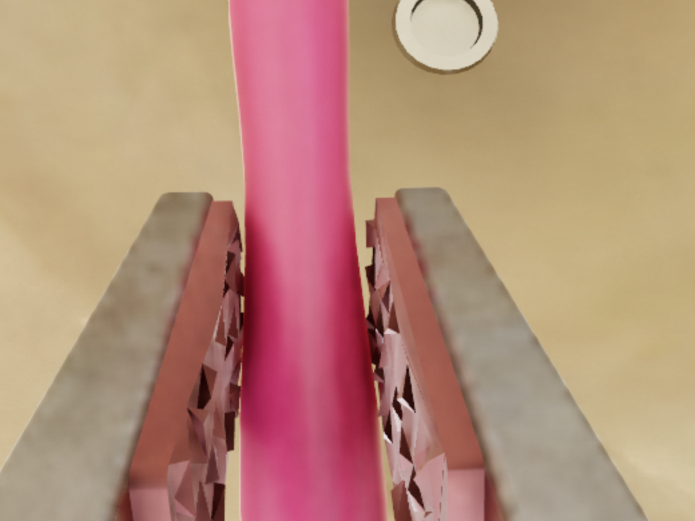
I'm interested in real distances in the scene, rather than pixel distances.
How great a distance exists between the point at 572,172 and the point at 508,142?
33 mm

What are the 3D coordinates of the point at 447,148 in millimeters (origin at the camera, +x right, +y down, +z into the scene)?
(46, -52, 329)

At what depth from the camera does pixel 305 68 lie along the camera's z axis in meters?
0.068

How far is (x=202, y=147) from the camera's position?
0.967ft

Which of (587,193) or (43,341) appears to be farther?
(587,193)

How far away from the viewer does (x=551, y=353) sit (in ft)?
0.852

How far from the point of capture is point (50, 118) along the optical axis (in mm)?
255

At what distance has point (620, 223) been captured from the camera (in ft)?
0.981

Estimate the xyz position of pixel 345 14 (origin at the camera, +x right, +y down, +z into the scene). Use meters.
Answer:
(0.000, -0.026, 0.073)

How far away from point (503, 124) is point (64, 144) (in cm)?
19.5

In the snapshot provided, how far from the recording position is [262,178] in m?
0.067

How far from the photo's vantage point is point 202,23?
31.6 cm

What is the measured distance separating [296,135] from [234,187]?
229mm

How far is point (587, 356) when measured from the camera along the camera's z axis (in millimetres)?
257

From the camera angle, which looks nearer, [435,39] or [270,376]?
[270,376]

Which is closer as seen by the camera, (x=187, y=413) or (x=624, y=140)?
(x=187, y=413)

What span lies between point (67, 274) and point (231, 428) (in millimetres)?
180
